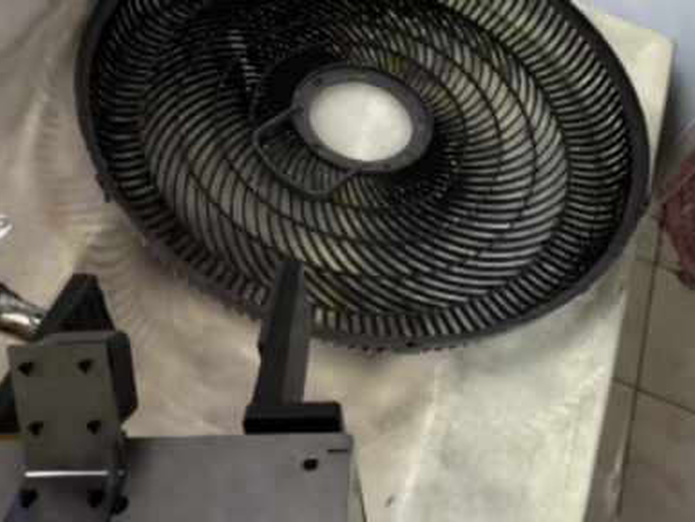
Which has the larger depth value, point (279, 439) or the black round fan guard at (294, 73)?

the black round fan guard at (294, 73)

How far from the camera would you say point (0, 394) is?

~23.5 cm

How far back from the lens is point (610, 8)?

~87.2 cm

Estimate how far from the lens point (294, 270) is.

~27.2 cm

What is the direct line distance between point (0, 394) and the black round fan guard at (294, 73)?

~53.7 cm

